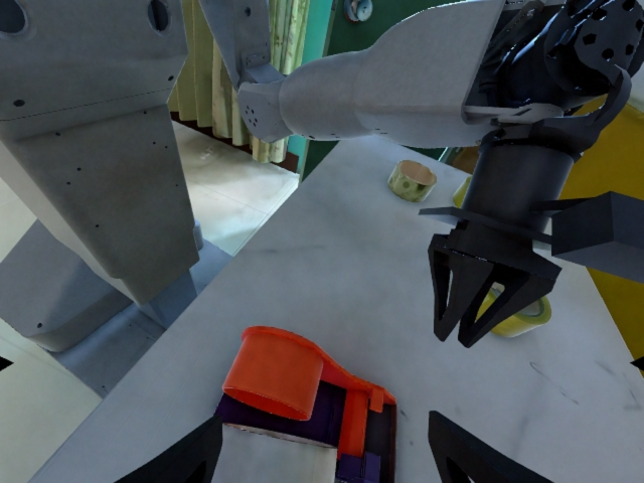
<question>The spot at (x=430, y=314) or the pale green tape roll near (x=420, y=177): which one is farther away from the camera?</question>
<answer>the pale green tape roll near (x=420, y=177)</answer>
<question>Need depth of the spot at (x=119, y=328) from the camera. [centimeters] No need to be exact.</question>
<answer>67 cm</answer>
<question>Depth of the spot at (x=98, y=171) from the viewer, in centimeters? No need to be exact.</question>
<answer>32 cm</answer>
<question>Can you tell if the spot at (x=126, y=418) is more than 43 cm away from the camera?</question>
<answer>no</answer>
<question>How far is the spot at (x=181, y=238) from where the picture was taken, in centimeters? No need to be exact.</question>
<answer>53 cm</answer>
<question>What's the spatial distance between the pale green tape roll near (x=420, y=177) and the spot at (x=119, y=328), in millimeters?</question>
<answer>892 mm</answer>
